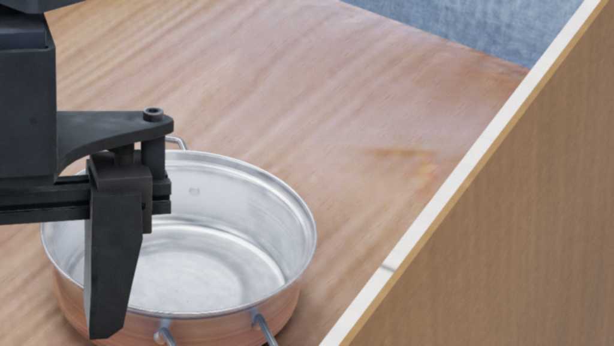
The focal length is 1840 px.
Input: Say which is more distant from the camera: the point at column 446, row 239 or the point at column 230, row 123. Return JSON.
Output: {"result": "point at column 230, row 123"}
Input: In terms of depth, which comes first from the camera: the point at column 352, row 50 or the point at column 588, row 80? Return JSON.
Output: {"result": "point at column 588, row 80"}
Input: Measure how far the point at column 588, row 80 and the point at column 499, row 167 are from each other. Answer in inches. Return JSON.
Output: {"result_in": 2.3}
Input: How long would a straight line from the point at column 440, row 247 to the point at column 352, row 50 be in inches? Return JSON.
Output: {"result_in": 15.0}
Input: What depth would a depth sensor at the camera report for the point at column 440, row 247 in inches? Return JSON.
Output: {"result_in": 18.4}
